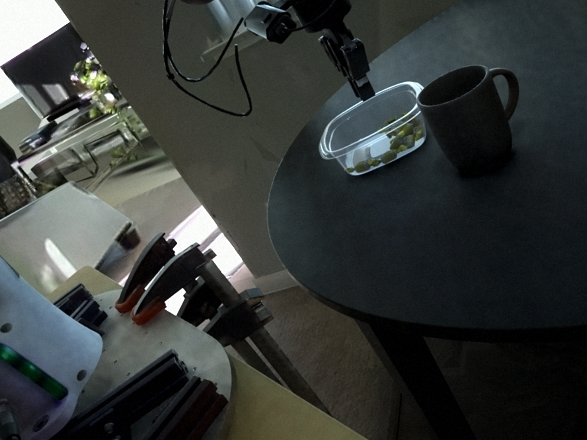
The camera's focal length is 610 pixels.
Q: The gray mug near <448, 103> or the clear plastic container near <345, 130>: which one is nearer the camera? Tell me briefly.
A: It's the gray mug.
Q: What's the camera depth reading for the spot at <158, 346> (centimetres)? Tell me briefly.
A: 58.8 centimeters or so.
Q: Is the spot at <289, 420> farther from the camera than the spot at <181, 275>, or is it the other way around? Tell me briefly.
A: The spot at <181, 275>, it's more distant.
